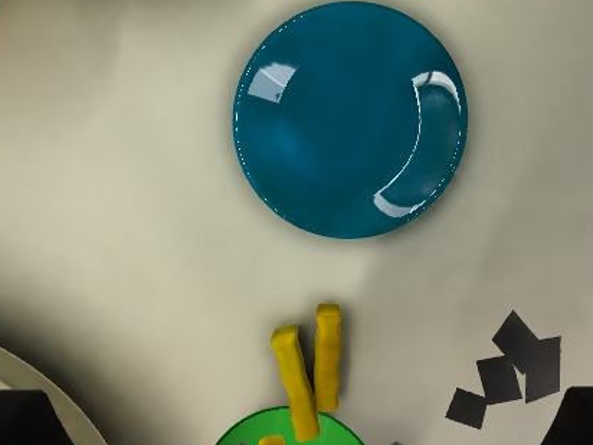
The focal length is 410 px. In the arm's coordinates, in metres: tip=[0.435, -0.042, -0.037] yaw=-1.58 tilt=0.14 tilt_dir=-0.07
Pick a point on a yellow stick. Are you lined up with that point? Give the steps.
Yellow stick: pixel (294, 382)
Where the gripper would land: (319, 362)
Gap right in the picture ≈ -0.011 m
Gap up in the picture ≈ -0.008 m
Picture right, in the arm's axes = (cos(yaw), sin(yaw)) = (cos(-1.58), sin(-1.58)) = (-0.009, -1.000)
Picture up, in the arm's axes = (-sin(yaw), cos(yaw)) = (1.000, -0.009)
Move = gap right × picture right + gap up × picture up = -0.011 × (-0.009, -1.000) + (-0.008) × (1.000, -0.009) = (-0.008, 0.011) m
Goal = tip + move = (0.435, -0.042) + (-0.008, 0.011) = (0.427, -0.031) m
Distance to move = √((-0.008)² + 0.011²) = 0.014 m
Lined up (within 0.02 m)? 0.014 < 0.02, so yes
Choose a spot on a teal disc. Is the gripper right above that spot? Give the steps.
Teal disc: pixel (357, 124)
Where the gripper would land: (319, 362)
Gap right in the picture ≈ 0.017 m
Gap up in the picture ≈ 0.109 m
Picture right, in the arm's axes = (cos(yaw), sin(yaw)) = (cos(-1.58), sin(-1.58)) = (-0.009, -1.000)
Picture up, in the arm's axes = (-sin(yaw), cos(yaw)) = (1.000, -0.009)
Move = gap right × picture right + gap up × picture up = 0.017 × (-0.009, -1.000) + 0.109 × (1.000, -0.009) = (0.109, -0.018) m
Goal = tip + move = (0.435, -0.042) + (0.109, -0.018) = (0.544, -0.060) m
Distance to move = √(0.109² + (-0.018)²) = 0.110 m
Lined up (within 0.02 m)? 0.110 ≥ 0.02, so no
